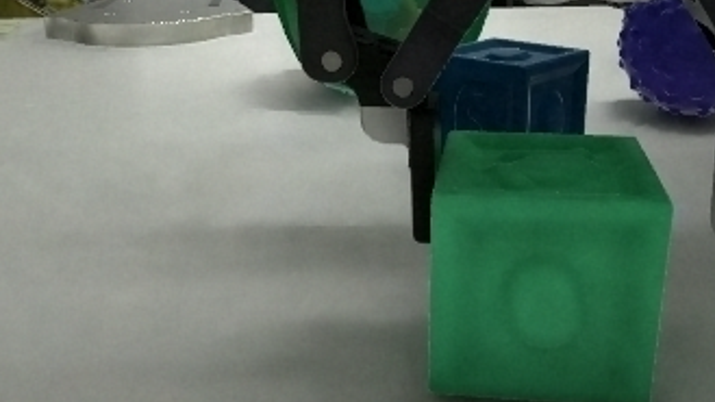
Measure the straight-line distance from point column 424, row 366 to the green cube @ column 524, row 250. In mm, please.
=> 48 mm
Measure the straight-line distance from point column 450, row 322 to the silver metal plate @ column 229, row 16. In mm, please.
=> 590 mm
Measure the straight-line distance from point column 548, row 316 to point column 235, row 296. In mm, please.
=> 106 mm
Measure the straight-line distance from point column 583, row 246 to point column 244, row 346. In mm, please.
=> 99 mm
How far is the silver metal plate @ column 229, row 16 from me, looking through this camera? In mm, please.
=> 730 mm
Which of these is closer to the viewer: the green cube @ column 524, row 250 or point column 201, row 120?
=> The green cube @ column 524, row 250
